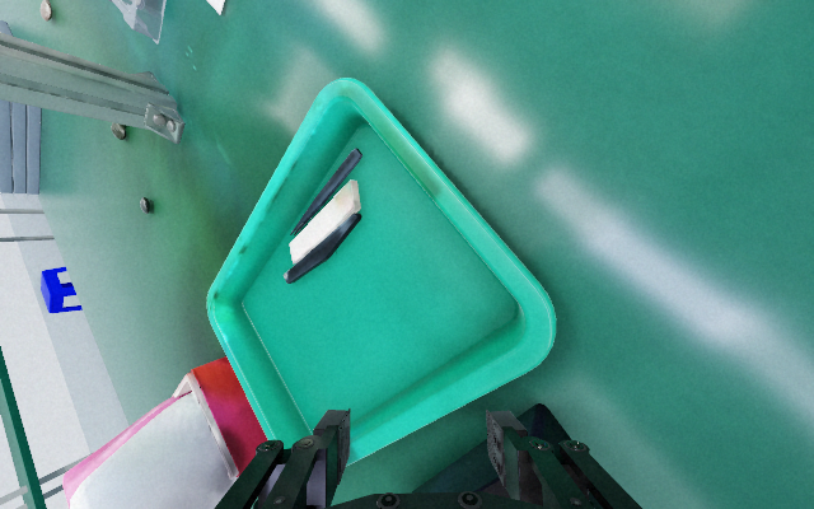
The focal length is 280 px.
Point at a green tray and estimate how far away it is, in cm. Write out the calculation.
Pixel: (372, 318)
Edges: (260, 197), (448, 412)
Size in pixels = √((448 − 260)² + (412 − 197)²) = 286 px
Physical size ≈ 20.3 cm
Distance from the camera = focal length × physical size / size in pixels = 280 × 20.3 / 286 = 19.9 cm
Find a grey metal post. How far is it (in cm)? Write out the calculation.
Pixel: (96, 90)
Edges: (82, 116), (96, 63)
Size in pixels = √((96 − 82)² + (116 − 63)²) = 55 px
Physical size ≈ 5.7 cm
Distance from the camera = focal length × physical size / size in pixels = 280 × 5.7 / 55 = 29.0 cm
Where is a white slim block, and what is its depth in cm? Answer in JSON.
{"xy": [341, 213], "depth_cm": 21.1}
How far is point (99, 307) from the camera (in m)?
0.594
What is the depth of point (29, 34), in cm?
62.9
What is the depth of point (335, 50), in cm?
20.9
